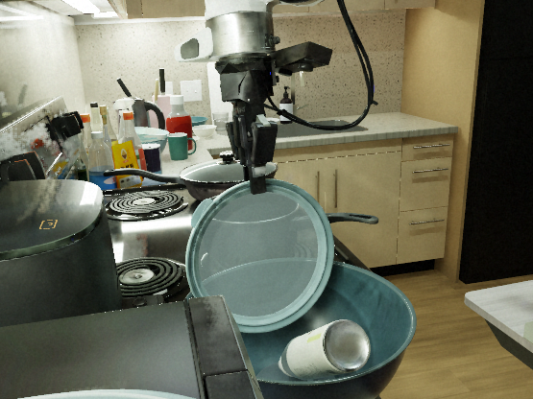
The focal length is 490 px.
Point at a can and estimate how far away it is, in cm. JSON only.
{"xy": [348, 354], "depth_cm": 50.0}
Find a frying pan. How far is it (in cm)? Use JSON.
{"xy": [198, 191], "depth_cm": 123.9}
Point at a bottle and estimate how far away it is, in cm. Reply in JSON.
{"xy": [127, 118], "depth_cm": 151.6}
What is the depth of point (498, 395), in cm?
182.9
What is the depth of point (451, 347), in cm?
212.2
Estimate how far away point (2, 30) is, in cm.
122.0
